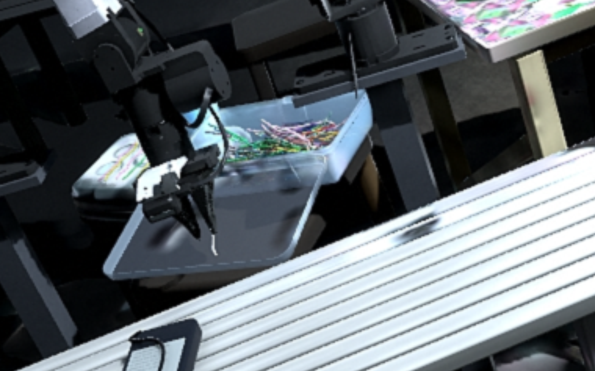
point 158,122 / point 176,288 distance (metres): 0.21
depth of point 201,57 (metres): 1.24
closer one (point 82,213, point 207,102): point 207,102
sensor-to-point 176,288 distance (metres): 1.34
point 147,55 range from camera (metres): 1.31
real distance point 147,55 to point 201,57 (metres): 0.10
